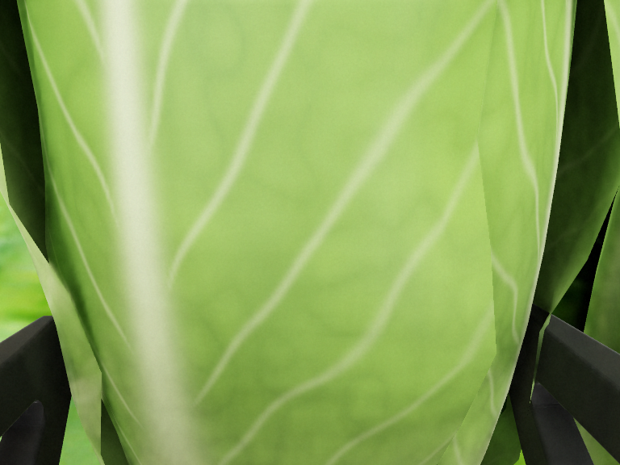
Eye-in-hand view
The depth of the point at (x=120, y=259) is 7.3 centimeters.
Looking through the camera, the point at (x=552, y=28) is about 7.3 centimeters away.
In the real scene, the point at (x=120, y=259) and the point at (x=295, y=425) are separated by 2.9 centimeters, point to point.
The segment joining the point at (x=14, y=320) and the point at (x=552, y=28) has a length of 12.9 centimeters.
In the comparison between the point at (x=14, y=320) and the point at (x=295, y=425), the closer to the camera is the point at (x=295, y=425).
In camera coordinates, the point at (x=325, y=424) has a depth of 8.0 centimeters.
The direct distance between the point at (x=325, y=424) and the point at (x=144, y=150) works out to 3.9 centimeters.
